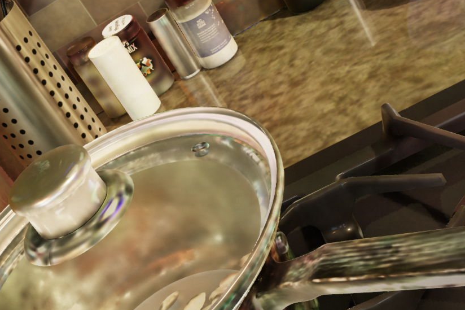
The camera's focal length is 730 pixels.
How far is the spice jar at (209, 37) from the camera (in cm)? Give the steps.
Actual size: about 8.2 cm
Opposite edges: (188, 2), (225, 63)
Size in pixels = sqrt((225 - 188)^2 + (63 - 2)^2) = 71 px
Distance from the camera = focal length * actual size / size in pixels = 730 * 8.2 / 71 = 84.3 cm
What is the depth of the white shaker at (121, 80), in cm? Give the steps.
Actual size: about 3.7 cm
Opposite edges: (110, 88), (139, 69)
Size in pixels = sqrt((139 - 110)^2 + (88 - 69)^2) = 35 px
Distance from the camera = focal length * actual size / size in pixels = 730 * 3.7 / 35 = 77.2 cm
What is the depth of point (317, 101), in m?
0.652
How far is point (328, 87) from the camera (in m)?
0.662
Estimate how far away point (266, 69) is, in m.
0.750
